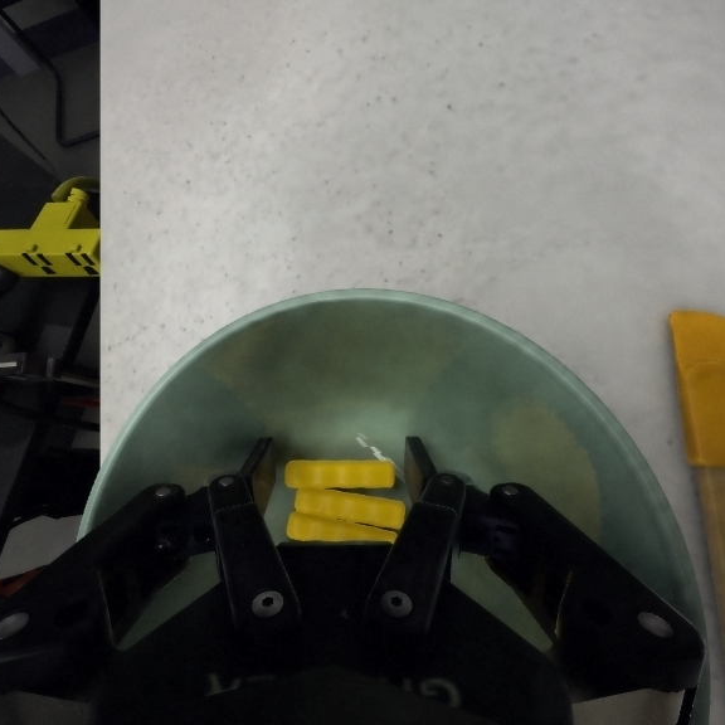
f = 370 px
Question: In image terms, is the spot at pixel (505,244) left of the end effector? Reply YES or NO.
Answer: NO

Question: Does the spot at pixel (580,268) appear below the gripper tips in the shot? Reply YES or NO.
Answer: NO

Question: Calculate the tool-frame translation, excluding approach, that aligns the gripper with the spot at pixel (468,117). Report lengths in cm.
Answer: 8 cm right, 17 cm up

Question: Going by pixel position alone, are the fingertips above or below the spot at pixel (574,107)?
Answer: Below

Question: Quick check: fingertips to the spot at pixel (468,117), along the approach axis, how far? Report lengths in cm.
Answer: Approx. 10 cm

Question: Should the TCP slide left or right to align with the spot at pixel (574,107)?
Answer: Right

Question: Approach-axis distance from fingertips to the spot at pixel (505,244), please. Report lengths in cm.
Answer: Approx. 6 cm

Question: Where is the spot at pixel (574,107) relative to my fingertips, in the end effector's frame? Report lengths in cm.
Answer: 14 cm right, 18 cm up, 9 cm forward

